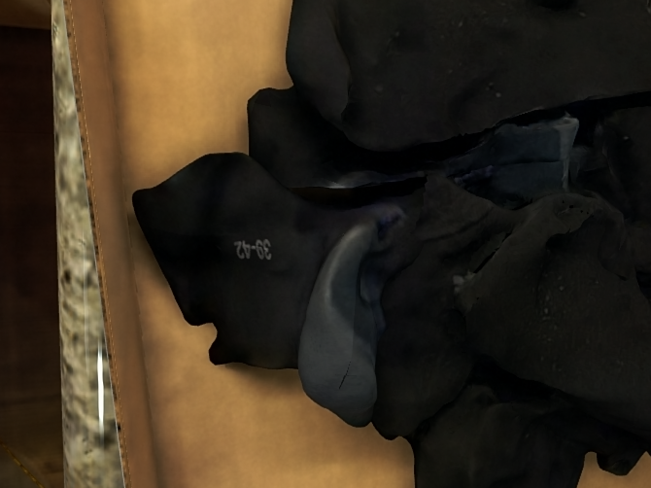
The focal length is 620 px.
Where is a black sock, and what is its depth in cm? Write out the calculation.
Pixel: (287, 288)
Edge pixels: (143, 232), (381, 303)
Span in the image = sqrt((381 - 143)^2 + (303 - 232)^2) = 248 px
Actual span ≈ 8.4 cm
Distance from the camera = focal length * actual span / span in the image = 620 * 8.4 / 248 = 21.0 cm
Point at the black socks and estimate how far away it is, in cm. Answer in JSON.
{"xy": [560, 362], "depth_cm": 23.3}
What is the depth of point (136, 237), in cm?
21.4
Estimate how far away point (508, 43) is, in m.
0.234
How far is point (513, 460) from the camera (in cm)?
23.4
